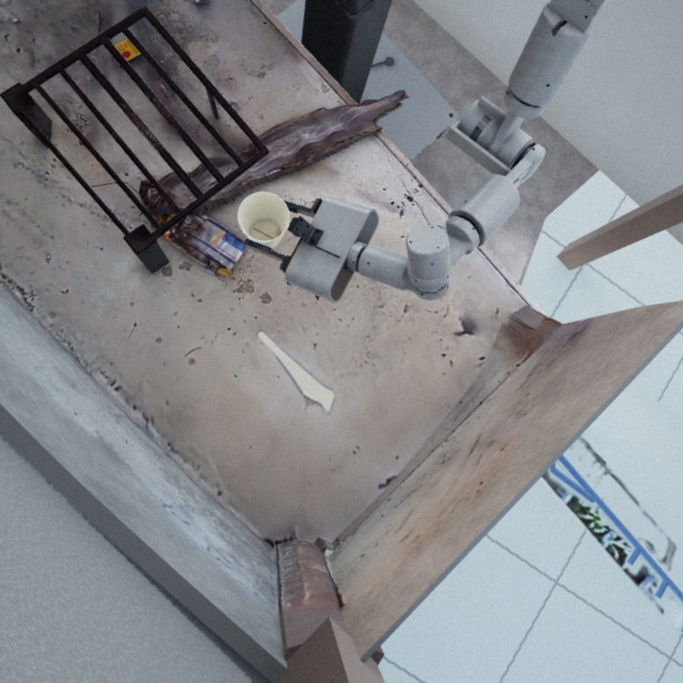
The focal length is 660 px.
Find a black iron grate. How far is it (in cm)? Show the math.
Pixel: (145, 242)
Edges: (73, 51), (203, 203)
Apparent size = √((203 - 73)² + (203 - 51)²) = 200 px
True size ≈ 32.4 cm
Depth = focal length × true size / apparent size = 660 × 32.4 / 200 = 106.9 cm
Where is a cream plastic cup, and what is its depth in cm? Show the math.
Pixel: (266, 209)
Edges: (254, 241), (272, 194)
Apparent size = √((272 - 254)² + (241 - 194)²) = 50 px
True size ≈ 8.7 cm
Depth = focal length × true size / apparent size = 660 × 8.7 / 50 = 114.8 cm
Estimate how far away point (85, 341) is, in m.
1.177
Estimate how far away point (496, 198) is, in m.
0.986
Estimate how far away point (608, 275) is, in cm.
235.4
